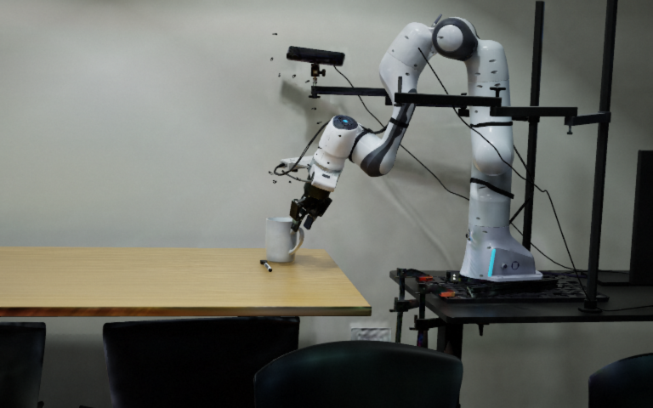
[request] Using depth, how far is the white cup near <275, 251> from the surface at <645, 42>?
Options: 142 cm | 77 cm
[reply] 142 cm
[request] Checking: how far is the surface at <623, 118> from my camera right now?
Options: 636 cm | 412 cm
[reply] 412 cm
[request] the depth at the white cup near <275, 251>?
Options: 360 cm | 195 cm
[reply] 360 cm
[request] The surface at <645, 42> — depth?
Options: 248 cm | 410 cm
[reply] 410 cm
[request] Give me the range from the camera to the surface at <59, 13>.
Options: 1629 cm | 785 cm | 183 cm | 379 cm
[reply] 379 cm
[request] Checking: how far is the surface at <642, 179> from my camera right now?
Options: 678 cm | 324 cm
[reply] 324 cm
[request] Let me know the depth of the surface at <581, 382>.
Options: 422 cm | 254 cm | 701 cm
[reply] 422 cm
[request] Estimate the real-world distance between the surface at <589, 81> and the surface at <377, 19>.
Options: 72 cm | 117 cm
[reply] 72 cm
